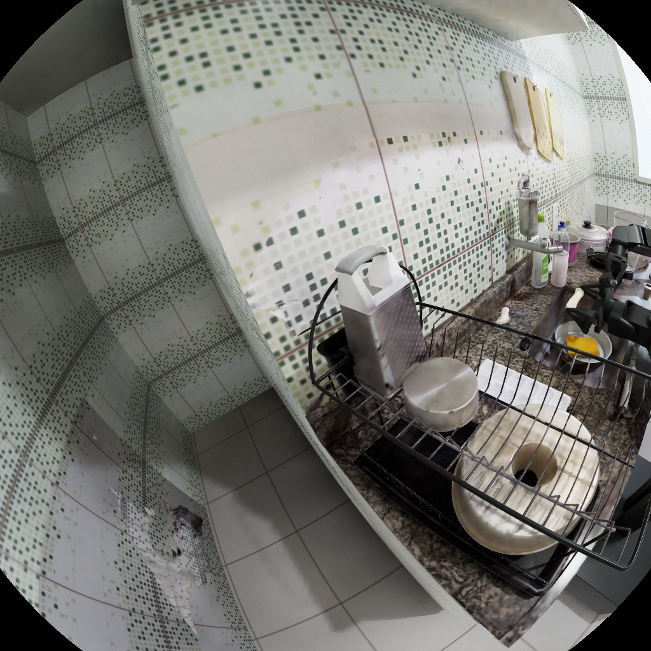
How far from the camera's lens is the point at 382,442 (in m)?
0.478

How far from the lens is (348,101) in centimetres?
33.7

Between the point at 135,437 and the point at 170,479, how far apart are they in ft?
1.000

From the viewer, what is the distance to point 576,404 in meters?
0.382

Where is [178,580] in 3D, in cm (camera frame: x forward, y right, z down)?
(65.2, -57.1, 99.0)

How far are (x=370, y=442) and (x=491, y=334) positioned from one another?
419 mm

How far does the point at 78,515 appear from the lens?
0.462 m

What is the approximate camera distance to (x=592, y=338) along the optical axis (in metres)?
0.609

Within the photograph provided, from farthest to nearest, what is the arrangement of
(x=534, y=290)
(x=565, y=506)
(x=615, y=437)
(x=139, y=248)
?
(x=139, y=248) > (x=534, y=290) > (x=615, y=437) > (x=565, y=506)

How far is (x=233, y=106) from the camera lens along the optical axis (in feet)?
0.898

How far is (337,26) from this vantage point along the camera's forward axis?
26.9 cm

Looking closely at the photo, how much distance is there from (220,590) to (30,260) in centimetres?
174.0

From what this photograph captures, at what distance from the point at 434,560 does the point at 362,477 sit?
0.661 feet

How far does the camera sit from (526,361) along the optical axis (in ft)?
1.725

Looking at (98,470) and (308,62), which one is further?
(98,470)

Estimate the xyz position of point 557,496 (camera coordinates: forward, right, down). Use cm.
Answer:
(13.4, 17.9, 13.2)
